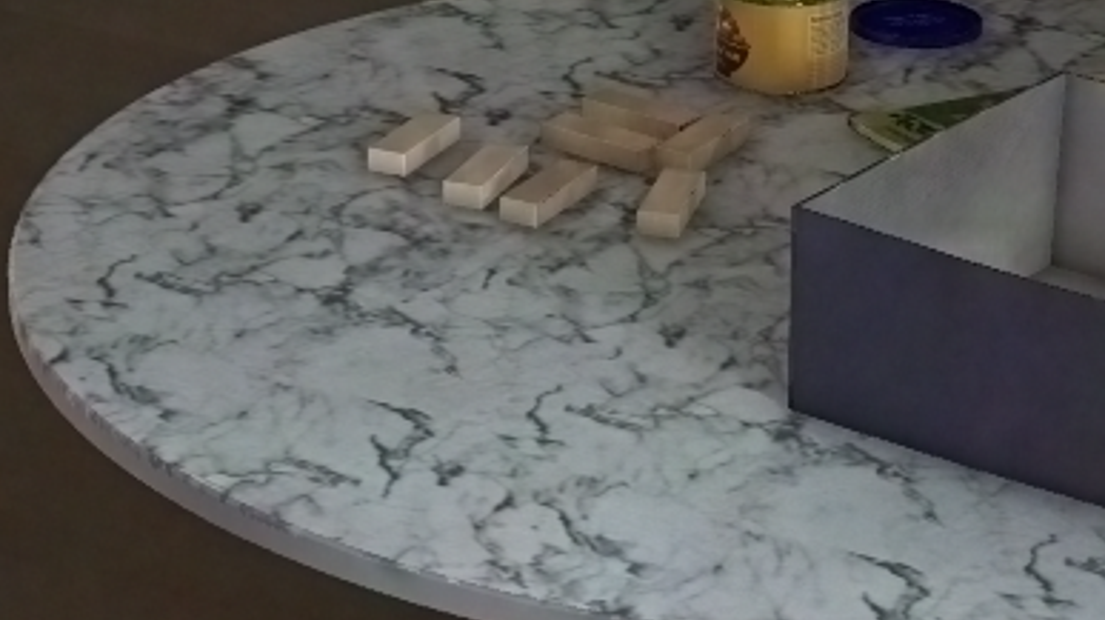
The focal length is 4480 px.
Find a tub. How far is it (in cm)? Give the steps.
Location: (760, 35)
Endpoints: (714, 35), (847, 35)
Size in the image = 847 - 714 = 133 px
Real size ≈ 8.3 cm
Distance = focal length × real size / size in the image = 4480 × 8.3 / 133 = 279.6 cm
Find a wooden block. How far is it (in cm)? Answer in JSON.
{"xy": [566, 135], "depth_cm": 270.3}
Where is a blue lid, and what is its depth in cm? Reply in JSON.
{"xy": [912, 21], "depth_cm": 292.9}
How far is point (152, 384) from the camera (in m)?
2.376
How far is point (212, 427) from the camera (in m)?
2.324
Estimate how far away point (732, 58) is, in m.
2.811
